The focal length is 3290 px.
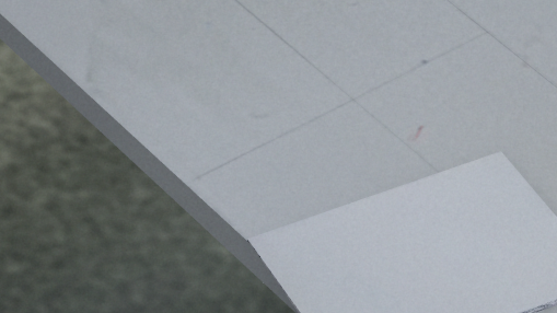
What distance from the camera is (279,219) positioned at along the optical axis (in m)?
1.649

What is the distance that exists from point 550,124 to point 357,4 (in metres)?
0.136

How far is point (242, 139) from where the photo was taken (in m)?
1.692

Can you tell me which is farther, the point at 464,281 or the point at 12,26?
the point at 12,26

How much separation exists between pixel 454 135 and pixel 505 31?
0.286 ft

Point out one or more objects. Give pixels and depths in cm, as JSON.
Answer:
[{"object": "white paper card", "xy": [428, 282], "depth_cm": 161.4}]

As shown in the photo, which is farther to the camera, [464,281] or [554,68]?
[554,68]

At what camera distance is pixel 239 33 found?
68.99 inches

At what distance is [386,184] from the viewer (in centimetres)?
166.9

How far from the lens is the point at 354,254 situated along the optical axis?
5.345 feet

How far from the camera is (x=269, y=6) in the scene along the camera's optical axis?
1769 millimetres

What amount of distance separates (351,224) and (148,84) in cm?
14.9

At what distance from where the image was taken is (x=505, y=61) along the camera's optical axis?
1.738m

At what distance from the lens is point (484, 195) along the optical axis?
1.661 m

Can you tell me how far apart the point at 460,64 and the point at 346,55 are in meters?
0.060

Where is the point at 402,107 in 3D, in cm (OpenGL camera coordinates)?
(6.4, 2.5, -171.1)

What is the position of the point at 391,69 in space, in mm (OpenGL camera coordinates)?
(59, 46, -1733)
